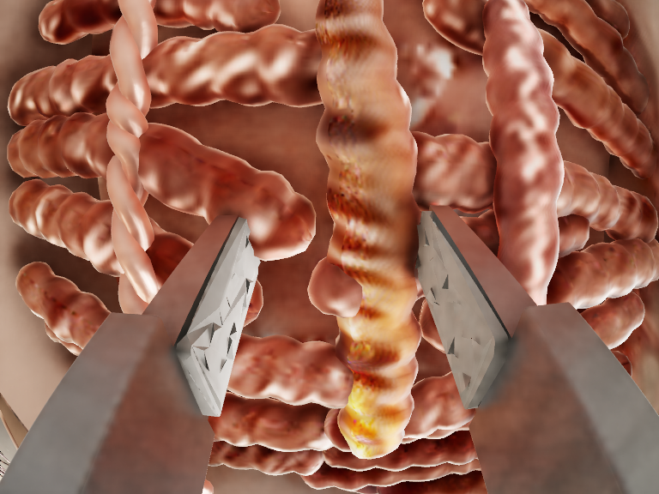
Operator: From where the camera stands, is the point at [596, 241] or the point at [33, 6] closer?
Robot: The point at [33, 6], I think.
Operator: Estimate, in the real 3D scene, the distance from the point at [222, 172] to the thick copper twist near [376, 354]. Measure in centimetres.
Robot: Roughly 5 cm in a straight line.
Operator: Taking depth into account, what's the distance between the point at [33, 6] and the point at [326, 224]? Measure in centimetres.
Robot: About 14 cm.
